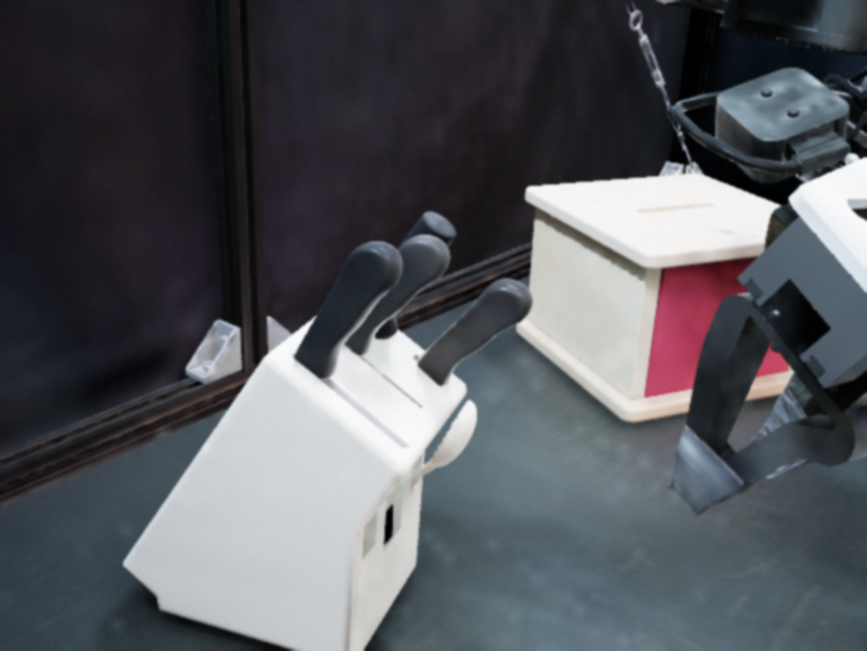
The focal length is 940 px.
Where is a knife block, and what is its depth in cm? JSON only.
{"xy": [308, 492], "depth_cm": 34.6}
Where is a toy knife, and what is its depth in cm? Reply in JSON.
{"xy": [375, 277], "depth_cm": 31.2}
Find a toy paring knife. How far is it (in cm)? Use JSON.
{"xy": [512, 303], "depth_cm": 34.9}
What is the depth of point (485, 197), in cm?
76.8
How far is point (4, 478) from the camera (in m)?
0.47
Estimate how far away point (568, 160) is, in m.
0.85
